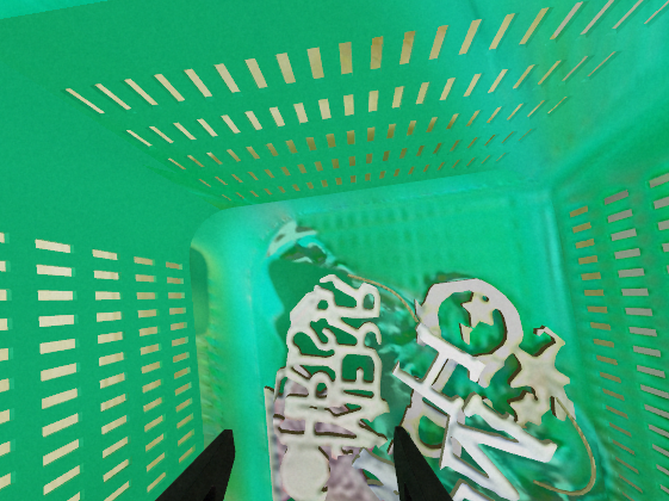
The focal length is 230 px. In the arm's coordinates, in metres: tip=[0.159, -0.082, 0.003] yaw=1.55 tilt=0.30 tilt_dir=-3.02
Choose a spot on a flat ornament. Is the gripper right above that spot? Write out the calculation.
Flat ornament: pixel (546, 379)
Going straight down, the gripper lands at: (321, 394)
Offset right in the image: about 0.113 m
Offset up in the image: about 0.010 m
Image right, in the arm's axes = (cos(yaw), sin(yaw)) = (cos(1.55), sin(1.55)) = (0.021, 1.000)
Image up, in the arm's axes = (-sin(yaw), cos(yaw)) = (-1.000, 0.021)
Move = offset right * image right + offset up * image up = 0.113 * (0.021, 1.000) + 0.010 * (-1.000, 0.021) = (-0.008, 0.113) m
New position = tip + move = (0.159, -0.082) + (-0.008, 0.113) = (0.151, 0.031) m
Distance to move = sqrt((-0.008)^2 + 0.113^2) = 0.113 m
Lined up (within 0.02 m)? 0.113 >= 0.02, so no
